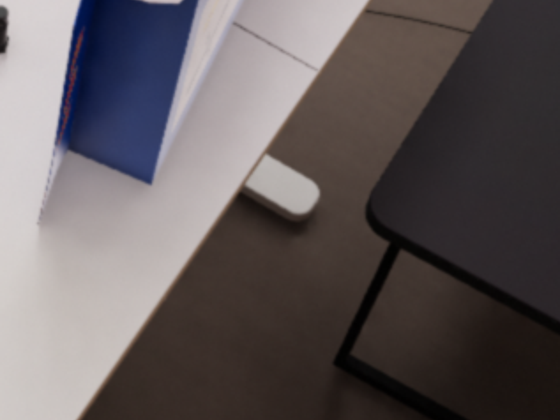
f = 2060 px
Q: Distance of the blue toy packaging box seen at 140,39 from the lens? Report lengths in m. Reply in plain English.
A: The depth is 1.65 m.
Q: From the camera's point of view, which is nearer: the point at 142,138 or the point at 235,378? Reply in plain English.
A: The nearer one is the point at 142,138.
Q: What depth would a depth sensor at the camera report for the point at 511,258? Report lengths in m. Reply in plain English.
A: The point at 511,258 sits about 2.22 m away.
Q: What's the range from the camera to the point at 552,36? Report lengths in m. Reply in plain English.
A: It's 2.38 m away.
Q: i need the depth for the point at 248,221
Report lengths in m. Reply in plain English.
A: About 2.68 m from the camera.
